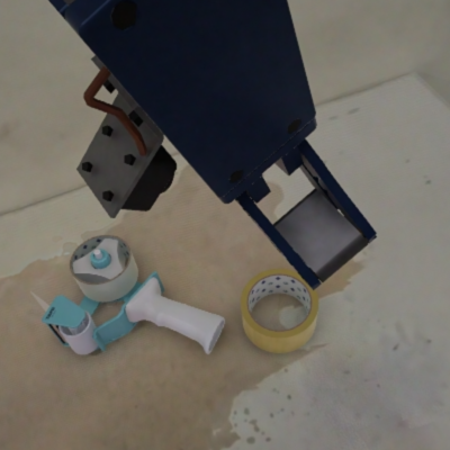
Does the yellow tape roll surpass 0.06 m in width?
Yep
